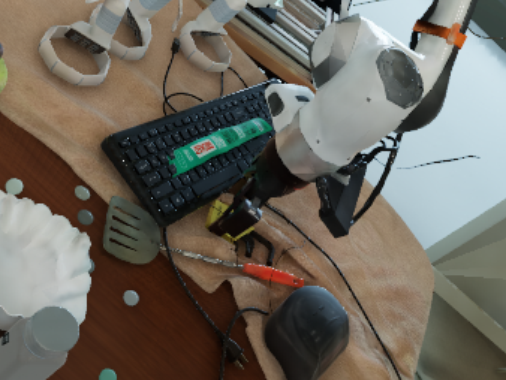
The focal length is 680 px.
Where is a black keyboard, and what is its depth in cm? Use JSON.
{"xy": [142, 153], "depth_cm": 87.7}
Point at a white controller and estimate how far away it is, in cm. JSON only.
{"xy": [108, 20], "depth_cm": 88.8}
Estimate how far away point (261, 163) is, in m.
0.847
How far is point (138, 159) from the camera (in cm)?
87.0
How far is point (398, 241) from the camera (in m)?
1.250
